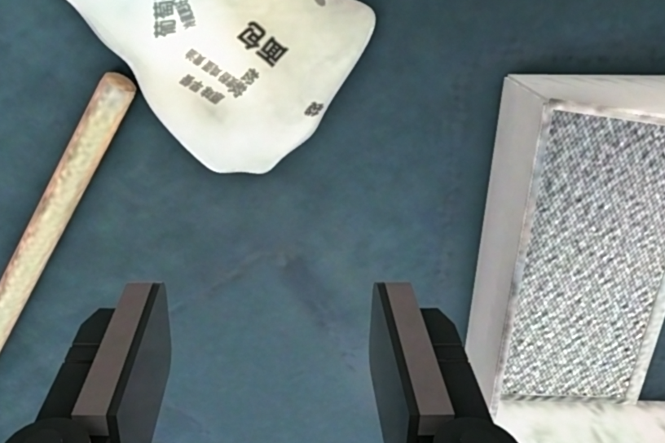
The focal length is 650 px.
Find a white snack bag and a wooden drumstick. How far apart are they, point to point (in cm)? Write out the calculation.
White snack bag: at (242, 54), depth ≈ 25.7 cm
Wooden drumstick: at (106, 97), depth ≈ 27.7 cm
Offset in the image plane ≈ 6.1 cm
Depth offset = 27.7 - 25.7 = 2.0 cm
Straight-line distance = sqrt(offset in the image plane^2 + depth offset^2) = sqrt(6.1^2 + 2.0^2) = 6.4 cm
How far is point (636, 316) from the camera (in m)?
0.346
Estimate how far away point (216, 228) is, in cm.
32.5
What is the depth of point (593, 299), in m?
0.341
